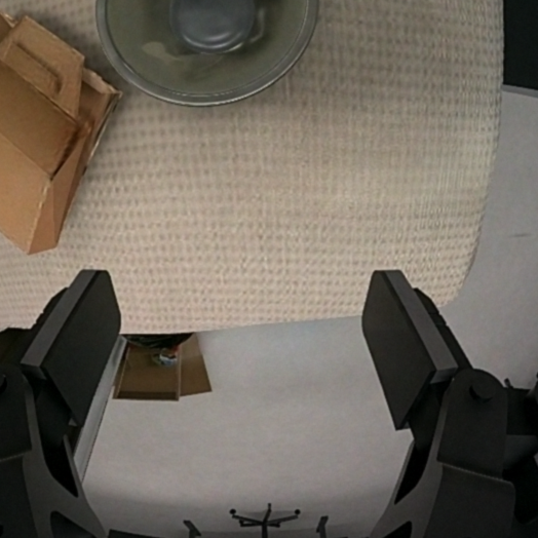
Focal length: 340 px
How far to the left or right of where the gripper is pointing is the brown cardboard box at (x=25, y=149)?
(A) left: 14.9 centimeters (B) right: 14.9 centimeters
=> (A)
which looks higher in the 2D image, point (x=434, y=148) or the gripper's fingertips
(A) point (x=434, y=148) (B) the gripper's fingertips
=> (A)
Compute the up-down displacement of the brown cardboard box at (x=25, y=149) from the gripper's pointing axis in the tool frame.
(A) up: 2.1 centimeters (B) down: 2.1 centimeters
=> (A)
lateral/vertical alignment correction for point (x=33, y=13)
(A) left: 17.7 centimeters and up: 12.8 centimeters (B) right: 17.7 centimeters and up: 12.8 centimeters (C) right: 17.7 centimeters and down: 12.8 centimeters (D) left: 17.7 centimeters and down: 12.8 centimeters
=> (A)
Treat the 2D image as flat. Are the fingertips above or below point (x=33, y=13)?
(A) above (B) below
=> (B)
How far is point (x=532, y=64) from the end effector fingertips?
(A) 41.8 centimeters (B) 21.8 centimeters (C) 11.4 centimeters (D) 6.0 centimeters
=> (A)
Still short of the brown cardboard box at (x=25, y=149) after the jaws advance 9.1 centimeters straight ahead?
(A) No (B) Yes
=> (B)
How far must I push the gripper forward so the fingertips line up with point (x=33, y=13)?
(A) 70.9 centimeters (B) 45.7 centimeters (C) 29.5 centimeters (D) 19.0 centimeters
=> (D)
